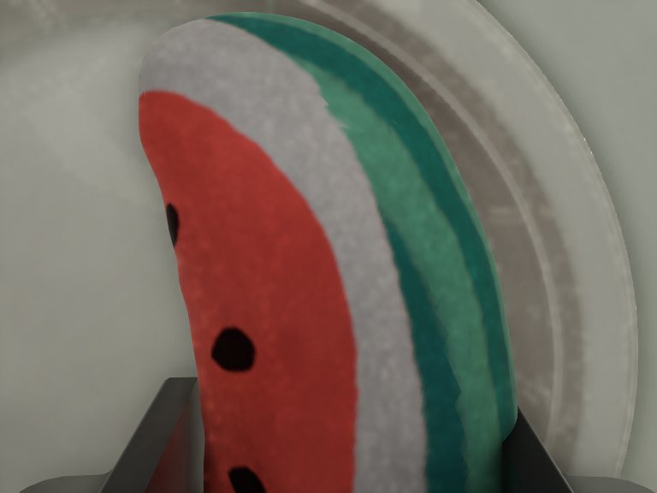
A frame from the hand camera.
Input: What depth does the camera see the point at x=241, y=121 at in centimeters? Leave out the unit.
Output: 8.3
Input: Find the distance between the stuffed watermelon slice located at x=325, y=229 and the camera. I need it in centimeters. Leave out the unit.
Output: 8.2
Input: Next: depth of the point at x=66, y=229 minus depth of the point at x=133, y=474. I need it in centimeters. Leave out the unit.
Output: 4.8
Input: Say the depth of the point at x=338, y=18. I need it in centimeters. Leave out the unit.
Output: 10.7
